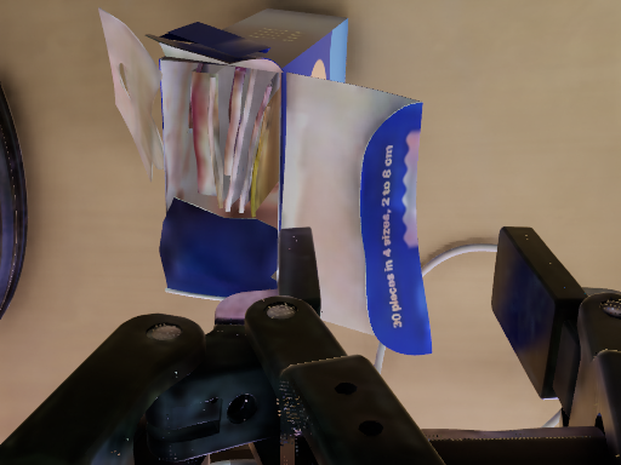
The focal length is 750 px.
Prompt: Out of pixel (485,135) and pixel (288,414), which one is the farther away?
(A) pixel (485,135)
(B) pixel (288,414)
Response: (A)

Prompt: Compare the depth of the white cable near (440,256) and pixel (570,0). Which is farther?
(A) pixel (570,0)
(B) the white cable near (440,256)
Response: (B)

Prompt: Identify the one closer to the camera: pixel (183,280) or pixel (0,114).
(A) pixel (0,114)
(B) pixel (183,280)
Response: (B)

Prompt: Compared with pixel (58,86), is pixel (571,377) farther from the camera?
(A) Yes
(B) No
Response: (B)

